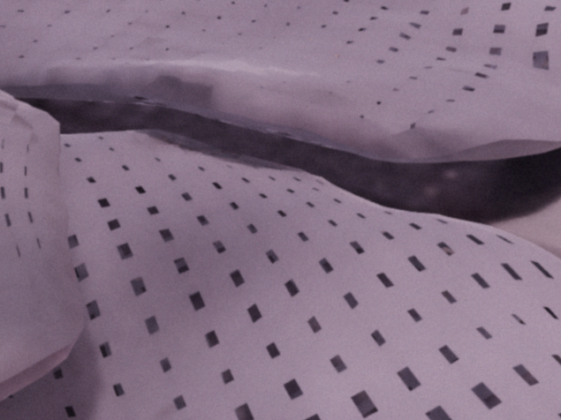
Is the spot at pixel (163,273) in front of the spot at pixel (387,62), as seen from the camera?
yes
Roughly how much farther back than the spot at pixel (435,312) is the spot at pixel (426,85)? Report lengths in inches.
3.1 in behind.
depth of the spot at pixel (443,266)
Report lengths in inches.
Roughly 8.1 in.
